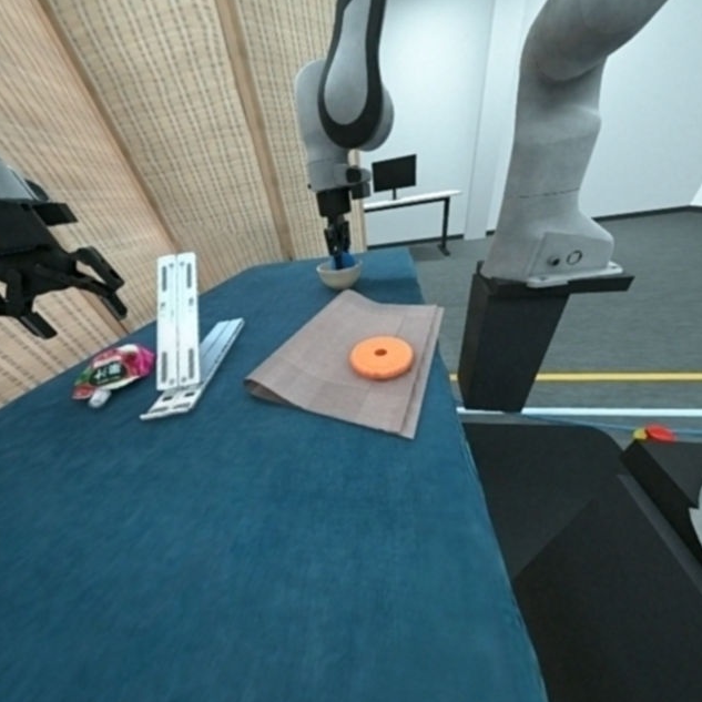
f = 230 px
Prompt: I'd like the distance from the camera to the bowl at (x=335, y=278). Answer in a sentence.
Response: The z-distance from the camera to the bowl at (x=335, y=278) is 22.2 inches.

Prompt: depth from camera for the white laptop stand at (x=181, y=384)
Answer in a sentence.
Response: The camera is separated from the white laptop stand at (x=181, y=384) by 12.9 inches.

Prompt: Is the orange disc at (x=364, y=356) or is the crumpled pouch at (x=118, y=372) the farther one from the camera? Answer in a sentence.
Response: For the orange disc at (x=364, y=356) versus the crumpled pouch at (x=118, y=372), the deeper object is the crumpled pouch.

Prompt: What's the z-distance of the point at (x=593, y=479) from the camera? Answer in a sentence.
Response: Looking through the camera, the point at (x=593, y=479) is about 25.6 inches away.

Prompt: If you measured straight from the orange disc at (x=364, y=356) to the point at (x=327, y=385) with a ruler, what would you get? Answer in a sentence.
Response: The orange disc at (x=364, y=356) and the point at (x=327, y=385) sit about 2.5 inches from each other.

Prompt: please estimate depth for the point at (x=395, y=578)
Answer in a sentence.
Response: The camera is separated from the point at (x=395, y=578) by 5.7 inches.

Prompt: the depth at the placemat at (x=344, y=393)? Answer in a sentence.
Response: By my estimate, the placemat at (x=344, y=393) is 11.1 inches from the camera.

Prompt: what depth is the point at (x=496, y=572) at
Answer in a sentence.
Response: Measured from the camera, the point at (x=496, y=572) is 5.5 inches away.

